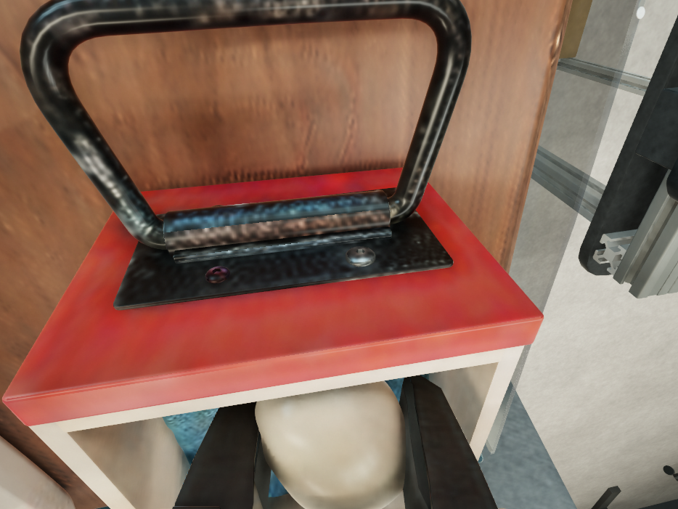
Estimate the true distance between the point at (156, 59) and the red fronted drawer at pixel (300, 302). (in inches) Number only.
3.5
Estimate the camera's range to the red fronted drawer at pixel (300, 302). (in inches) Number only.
3.5
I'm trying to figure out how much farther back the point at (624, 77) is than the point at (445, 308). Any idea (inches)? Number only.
17.7
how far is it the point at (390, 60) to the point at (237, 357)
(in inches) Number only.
4.3
